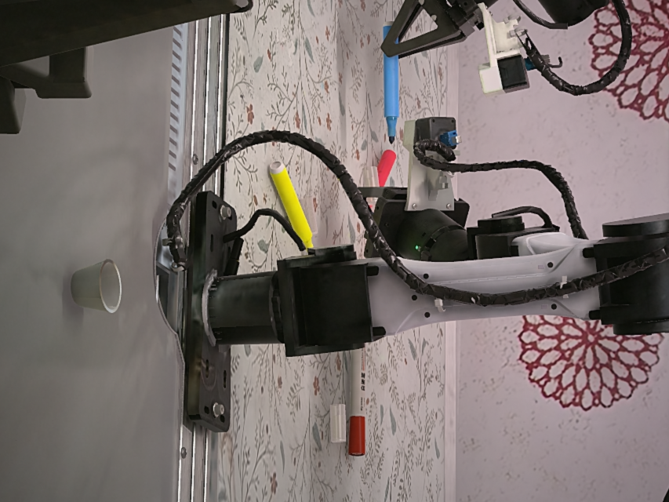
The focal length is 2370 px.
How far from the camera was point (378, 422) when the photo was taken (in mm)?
2497

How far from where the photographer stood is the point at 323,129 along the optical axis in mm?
2393

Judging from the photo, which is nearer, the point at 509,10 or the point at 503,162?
the point at 503,162

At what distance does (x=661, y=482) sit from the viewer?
2689mm

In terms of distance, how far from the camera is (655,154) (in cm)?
279.6

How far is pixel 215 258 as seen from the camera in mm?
2030

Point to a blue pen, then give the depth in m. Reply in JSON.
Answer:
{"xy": [388, 69], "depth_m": 2.388}

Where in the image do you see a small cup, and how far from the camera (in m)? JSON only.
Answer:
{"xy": [102, 277], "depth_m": 1.803}

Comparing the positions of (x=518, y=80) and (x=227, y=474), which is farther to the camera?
(x=518, y=80)

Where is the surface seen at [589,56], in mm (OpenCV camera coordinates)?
(307, -235, 2855)

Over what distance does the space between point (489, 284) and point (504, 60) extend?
0.470 m

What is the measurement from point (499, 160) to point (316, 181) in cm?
54.3

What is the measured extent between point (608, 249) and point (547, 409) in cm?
86.8

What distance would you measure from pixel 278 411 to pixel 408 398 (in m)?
0.421

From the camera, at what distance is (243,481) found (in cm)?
210.6

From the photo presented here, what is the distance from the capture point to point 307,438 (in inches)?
89.72

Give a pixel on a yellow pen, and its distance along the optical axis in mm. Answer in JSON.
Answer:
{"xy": [294, 210], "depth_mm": 2256}

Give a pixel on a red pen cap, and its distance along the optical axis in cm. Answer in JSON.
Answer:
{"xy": [358, 422], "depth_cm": 239.2}

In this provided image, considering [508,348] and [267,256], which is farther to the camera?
[508,348]

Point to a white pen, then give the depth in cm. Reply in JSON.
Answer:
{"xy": [359, 375], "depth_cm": 240.6}

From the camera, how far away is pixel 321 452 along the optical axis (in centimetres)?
231.5

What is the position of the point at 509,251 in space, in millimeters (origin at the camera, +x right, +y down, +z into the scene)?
(156, 0, 2121)
